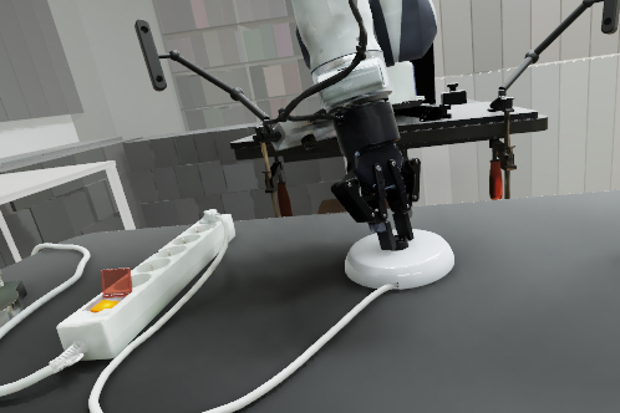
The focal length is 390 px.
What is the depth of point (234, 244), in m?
0.643
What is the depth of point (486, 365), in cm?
31.2
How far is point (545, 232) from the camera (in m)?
0.543
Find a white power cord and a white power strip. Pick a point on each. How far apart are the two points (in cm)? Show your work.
White power cord: pixel (96, 409), depth ≈ 30.5 cm
White power strip: pixel (163, 281), depth ≈ 46.7 cm
Difference in the image plane ≈ 7.3 cm
Depth difference = 46.7 − 30.5 = 16.2 cm
Distance = √(difference in the image plane² + depth difference²) = √(7.3² + 16.2²) = 17.8 cm
